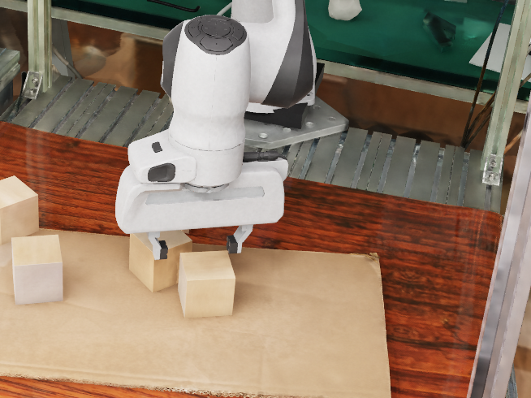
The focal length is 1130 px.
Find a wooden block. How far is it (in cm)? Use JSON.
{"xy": [205, 292], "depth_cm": 137.6}
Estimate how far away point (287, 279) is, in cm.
147.4
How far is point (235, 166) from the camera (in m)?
1.287
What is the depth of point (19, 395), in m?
1.262
